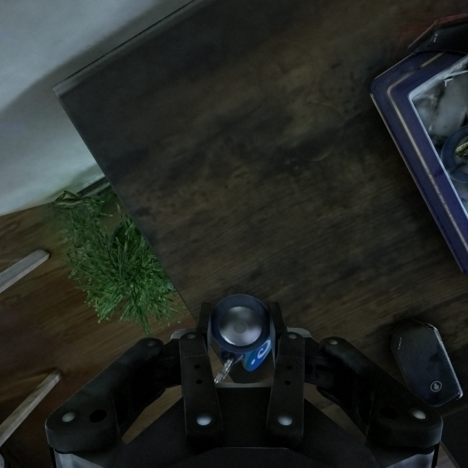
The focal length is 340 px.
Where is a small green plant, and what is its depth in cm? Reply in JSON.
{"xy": [134, 256], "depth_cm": 59.6}
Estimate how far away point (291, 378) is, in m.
0.131
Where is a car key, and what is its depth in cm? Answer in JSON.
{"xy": [434, 373], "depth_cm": 25.3}
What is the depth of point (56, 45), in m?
0.200
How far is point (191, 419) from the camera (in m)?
0.111
